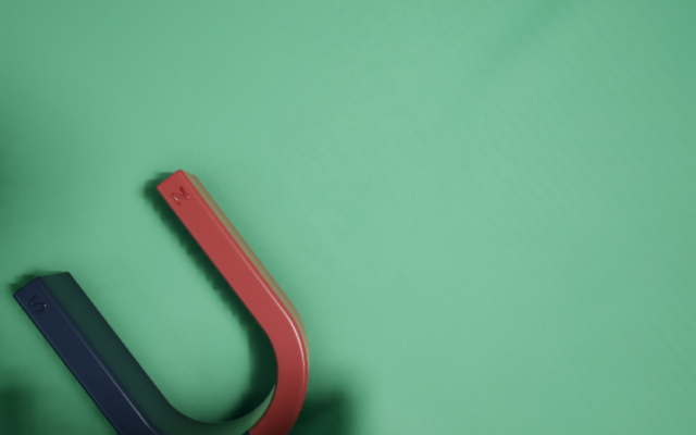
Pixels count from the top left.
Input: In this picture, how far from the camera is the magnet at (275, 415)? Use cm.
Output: It's roughly 15.7 centimeters from the lens.
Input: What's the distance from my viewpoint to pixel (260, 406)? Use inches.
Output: It's about 6.8 inches away.
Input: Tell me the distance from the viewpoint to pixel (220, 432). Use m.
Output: Approximately 0.166 meters.
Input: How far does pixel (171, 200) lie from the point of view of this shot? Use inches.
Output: The depth is 6.2 inches.
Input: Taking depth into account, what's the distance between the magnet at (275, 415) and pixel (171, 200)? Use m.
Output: Somewhere around 0.068 meters.
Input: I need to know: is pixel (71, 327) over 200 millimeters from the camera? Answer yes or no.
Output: no
